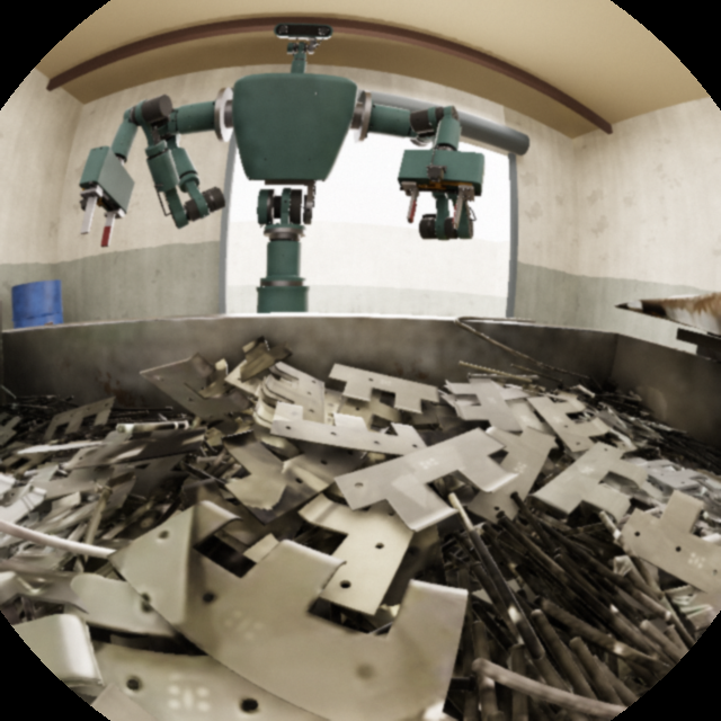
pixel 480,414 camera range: 0.232 meters
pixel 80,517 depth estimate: 0.071 meters
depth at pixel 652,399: 0.291 meters
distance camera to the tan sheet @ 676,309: 0.165 meters
